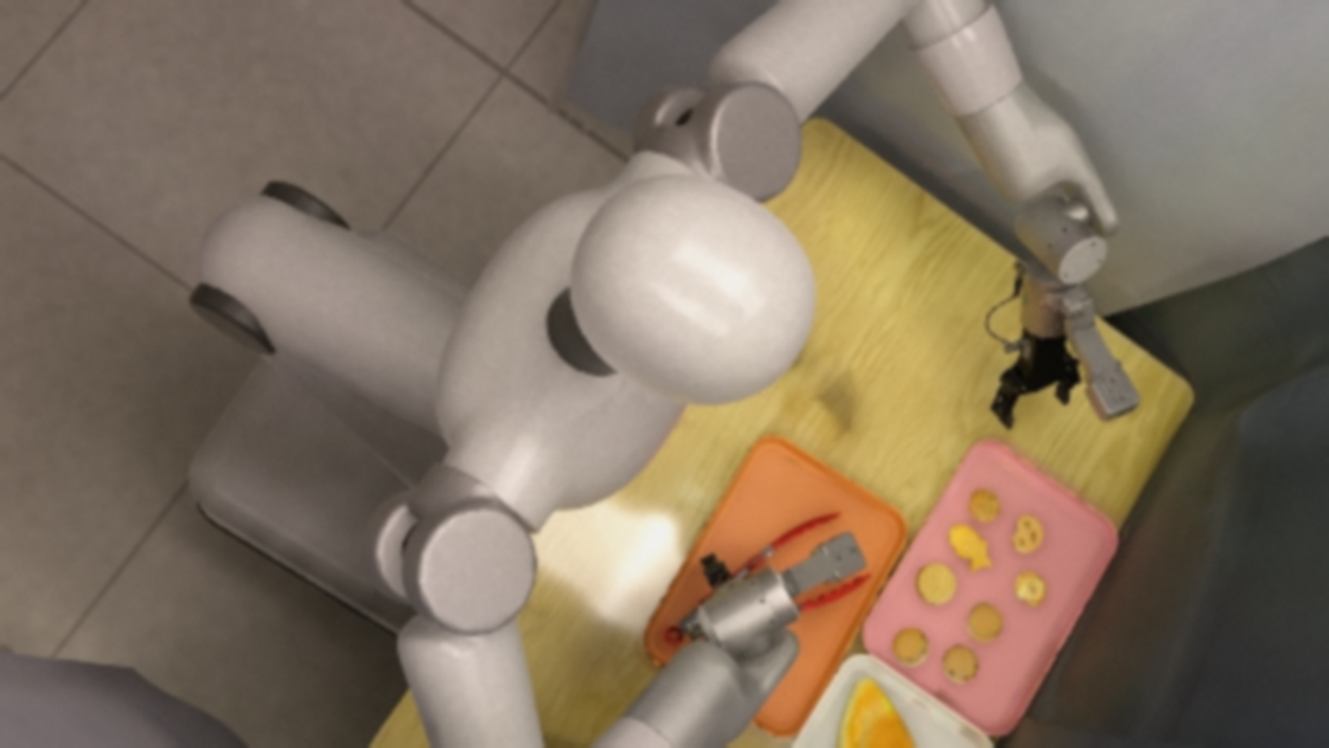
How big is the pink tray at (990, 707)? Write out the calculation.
True span: about 30.2 cm
Edges: (928, 693), (1056, 480)
Apparent span = sqrt((1056 - 928)^2 + (693 - 480)^2) = 249 px
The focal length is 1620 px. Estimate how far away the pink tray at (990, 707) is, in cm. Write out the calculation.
Depth = focal length * true span / apparent span = 1620 * 30.2 / 249 = 196.5 cm
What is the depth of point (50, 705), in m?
1.242
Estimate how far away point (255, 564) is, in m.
2.496
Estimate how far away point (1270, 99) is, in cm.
150.2
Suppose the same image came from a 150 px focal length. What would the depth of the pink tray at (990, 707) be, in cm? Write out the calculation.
Depth = focal length * true span / apparent span = 150 * 30.2 / 249 = 18.2 cm
